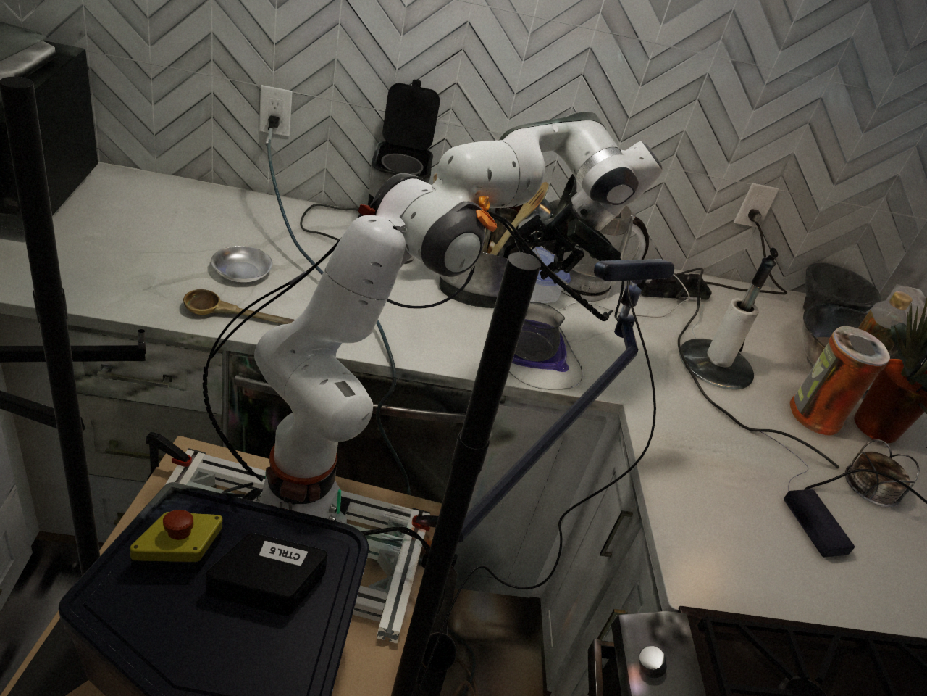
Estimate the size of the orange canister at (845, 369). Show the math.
Actual size ≈ 25.0 cm
Edges: (807, 427), (869, 333)
Size in the image = √((869 − 807)² + (427 − 333)²) = 113 px
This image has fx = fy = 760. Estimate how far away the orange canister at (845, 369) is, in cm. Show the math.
Distance = focal length × actual size / size in the image = 760 × 25.0 / 113 = 168.1 cm
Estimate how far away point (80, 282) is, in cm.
165.2
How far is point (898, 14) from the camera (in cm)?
177.7
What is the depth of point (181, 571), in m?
1.152
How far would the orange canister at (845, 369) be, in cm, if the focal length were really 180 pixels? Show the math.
Distance = focal length × actual size / size in the image = 180 × 25.0 / 113 = 39.8 cm
